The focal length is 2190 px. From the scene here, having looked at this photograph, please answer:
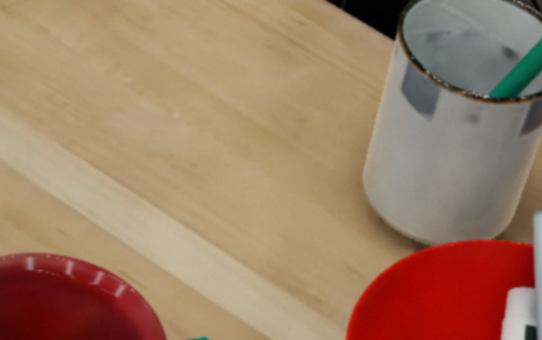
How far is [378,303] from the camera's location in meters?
0.842

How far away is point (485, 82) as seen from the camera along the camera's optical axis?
0.977 metres

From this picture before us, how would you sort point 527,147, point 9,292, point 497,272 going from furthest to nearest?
point 527,147
point 497,272
point 9,292

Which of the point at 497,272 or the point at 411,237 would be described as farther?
the point at 411,237

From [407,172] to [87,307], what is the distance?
182mm

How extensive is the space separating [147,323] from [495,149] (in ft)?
0.641

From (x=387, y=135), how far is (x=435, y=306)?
9.9 cm

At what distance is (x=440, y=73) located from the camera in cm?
97.7

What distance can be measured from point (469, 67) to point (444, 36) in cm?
2.2

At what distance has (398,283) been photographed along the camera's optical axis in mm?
846

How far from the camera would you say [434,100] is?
0.904m

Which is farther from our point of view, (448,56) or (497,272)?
(448,56)

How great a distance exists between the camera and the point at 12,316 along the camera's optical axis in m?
0.819

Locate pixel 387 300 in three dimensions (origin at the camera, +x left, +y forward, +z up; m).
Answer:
(-0.045, 0.847, -0.050)

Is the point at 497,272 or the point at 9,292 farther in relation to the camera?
the point at 497,272

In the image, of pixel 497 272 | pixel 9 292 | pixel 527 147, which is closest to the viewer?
pixel 9 292

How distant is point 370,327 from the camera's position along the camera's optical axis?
84.6cm

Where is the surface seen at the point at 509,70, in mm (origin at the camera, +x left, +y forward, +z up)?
(-106, 967, 44)

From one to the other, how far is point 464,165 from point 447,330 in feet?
0.264

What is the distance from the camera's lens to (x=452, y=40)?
96.5cm

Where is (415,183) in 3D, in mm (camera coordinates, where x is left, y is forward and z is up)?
(-62, 935, -6)

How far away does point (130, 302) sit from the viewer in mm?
801
